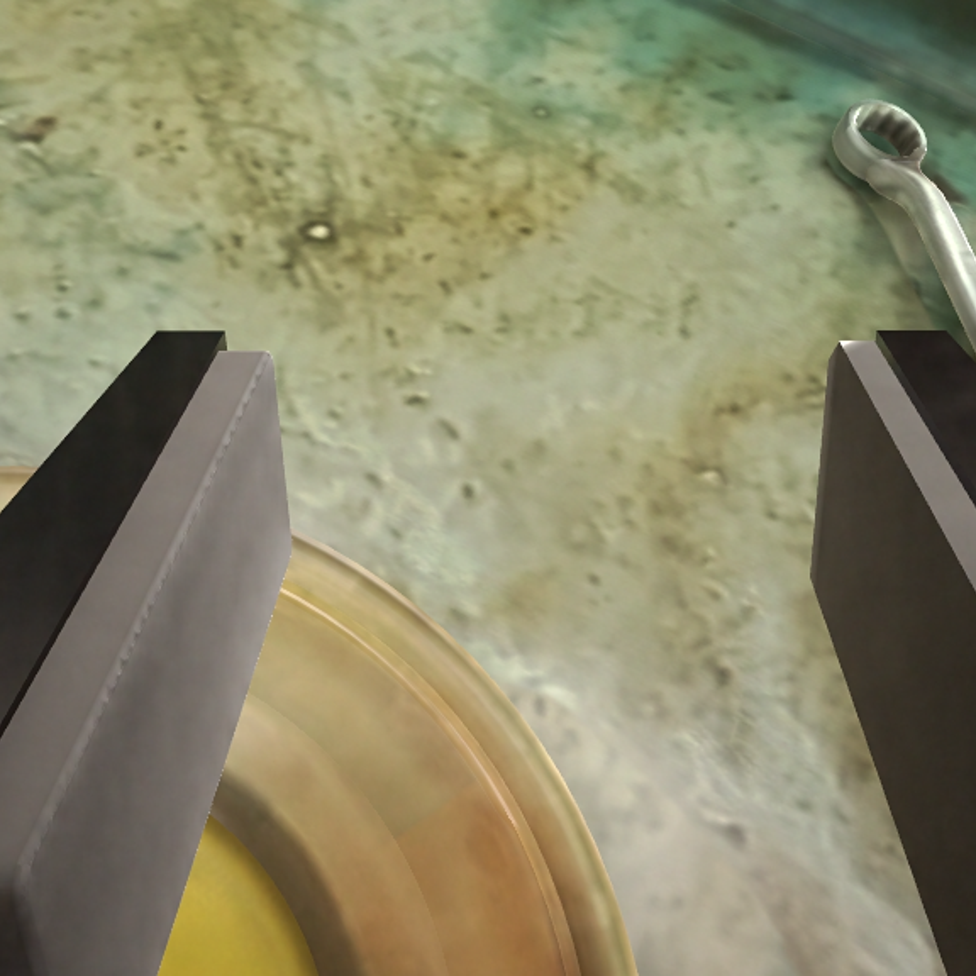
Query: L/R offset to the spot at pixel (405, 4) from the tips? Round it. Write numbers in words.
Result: left two inches
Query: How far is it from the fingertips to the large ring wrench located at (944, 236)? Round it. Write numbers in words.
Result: sixteen inches
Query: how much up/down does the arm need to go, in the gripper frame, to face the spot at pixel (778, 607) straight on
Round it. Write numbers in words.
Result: down six inches
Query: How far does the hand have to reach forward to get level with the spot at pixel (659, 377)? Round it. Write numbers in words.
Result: eleven inches
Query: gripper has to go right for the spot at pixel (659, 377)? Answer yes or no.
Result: yes
